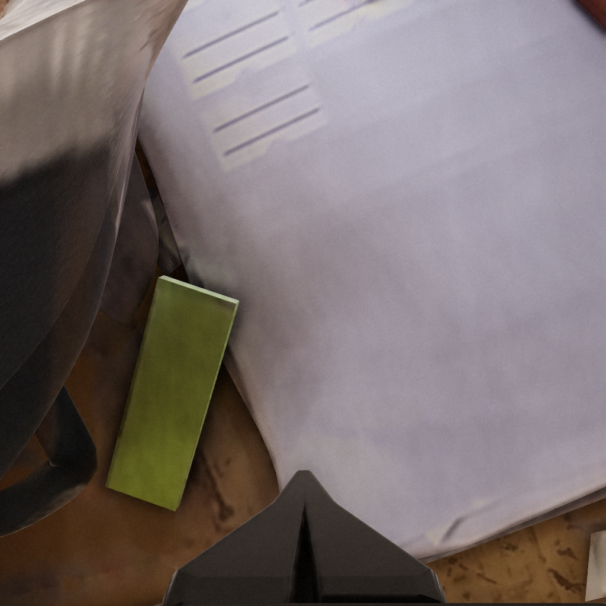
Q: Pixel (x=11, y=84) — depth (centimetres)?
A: 7.0 centimetres, roughly.
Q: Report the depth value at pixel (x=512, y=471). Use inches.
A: About 7.0 inches.
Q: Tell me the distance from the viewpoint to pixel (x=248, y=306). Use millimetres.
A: About 173 millimetres from the camera.
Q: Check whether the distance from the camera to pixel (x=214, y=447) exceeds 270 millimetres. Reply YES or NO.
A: NO
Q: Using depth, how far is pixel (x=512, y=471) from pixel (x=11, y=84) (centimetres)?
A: Roughly 17.2 centimetres.
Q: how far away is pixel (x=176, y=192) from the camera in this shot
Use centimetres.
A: Roughly 16.8 centimetres from the viewpoint.
